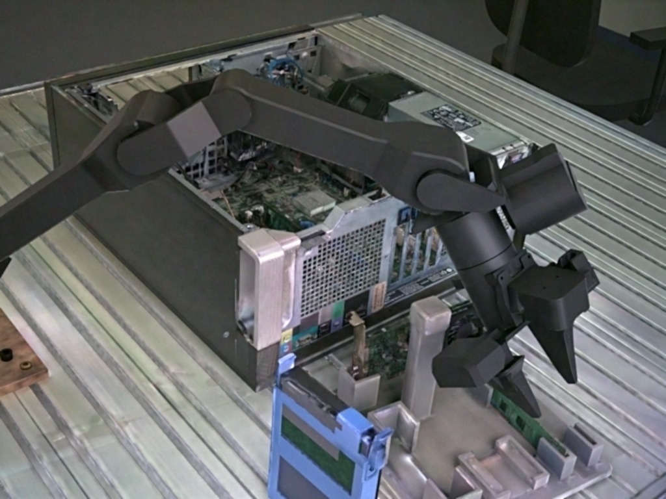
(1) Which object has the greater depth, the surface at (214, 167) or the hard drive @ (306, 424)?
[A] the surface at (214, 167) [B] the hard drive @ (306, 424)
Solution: [A]
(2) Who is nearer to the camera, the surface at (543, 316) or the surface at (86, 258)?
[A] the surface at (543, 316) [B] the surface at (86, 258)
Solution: [A]
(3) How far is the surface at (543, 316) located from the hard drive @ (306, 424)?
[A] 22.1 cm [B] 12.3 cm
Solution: [A]
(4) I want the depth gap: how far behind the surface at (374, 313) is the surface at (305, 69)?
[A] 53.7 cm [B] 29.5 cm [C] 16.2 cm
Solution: [B]
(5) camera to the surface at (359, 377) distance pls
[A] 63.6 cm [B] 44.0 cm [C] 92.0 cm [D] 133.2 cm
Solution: [C]
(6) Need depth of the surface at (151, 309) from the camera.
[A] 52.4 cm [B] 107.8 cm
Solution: [B]
